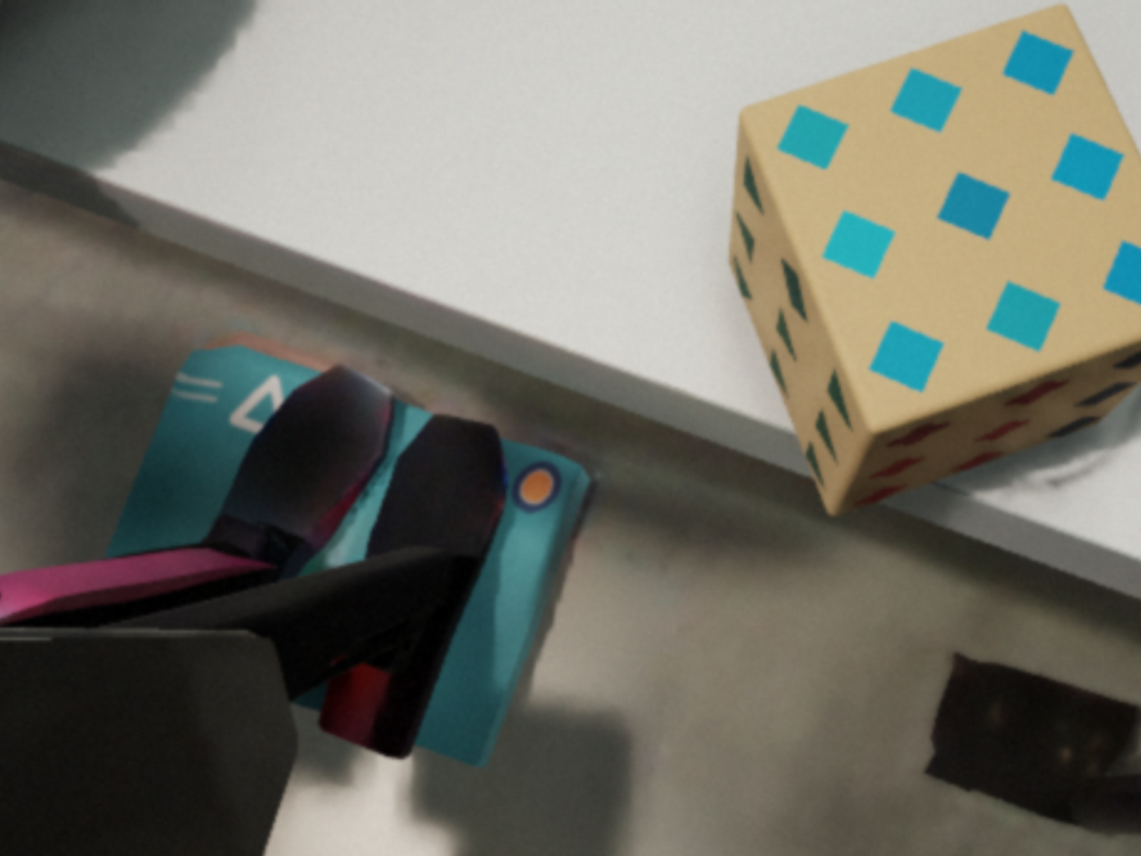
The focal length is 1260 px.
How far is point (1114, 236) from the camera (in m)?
0.195
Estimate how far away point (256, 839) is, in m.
0.089
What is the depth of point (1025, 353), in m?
0.191
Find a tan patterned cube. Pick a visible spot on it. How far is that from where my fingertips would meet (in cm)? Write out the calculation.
Where the fingertips would meet: pixel (774, 686), depth ≈ 9.5 cm
Tan patterned cube: pixel (948, 281), depth ≈ 19.4 cm
Forward = object depth - fingertip depth = 19.4 - 9.5 = 9.9 cm
Right of the fingertips ≈ 3.4 cm
Down from the fingertips ≈ -4.7 cm
Distance = √(forward² + right² + down²) = √(9.9² + 3.4² + (-4.7)²) = 11.5 cm
